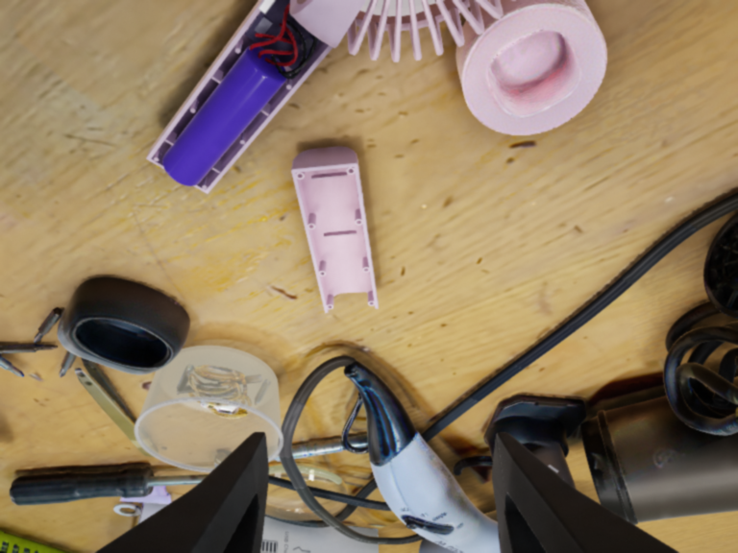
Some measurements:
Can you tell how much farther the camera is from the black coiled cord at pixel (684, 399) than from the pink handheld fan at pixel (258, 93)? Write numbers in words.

Eleven centimetres.

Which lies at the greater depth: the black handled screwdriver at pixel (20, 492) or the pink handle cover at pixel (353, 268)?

The black handled screwdriver.

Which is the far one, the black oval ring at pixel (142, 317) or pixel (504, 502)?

The black oval ring at pixel (142, 317).

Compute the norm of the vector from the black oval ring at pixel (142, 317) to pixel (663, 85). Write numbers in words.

Twenty-two centimetres.

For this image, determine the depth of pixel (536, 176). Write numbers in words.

Twenty-four centimetres.

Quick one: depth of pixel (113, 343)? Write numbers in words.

Twenty-nine centimetres.

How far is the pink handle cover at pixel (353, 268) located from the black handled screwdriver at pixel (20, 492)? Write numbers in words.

Twenty-seven centimetres.

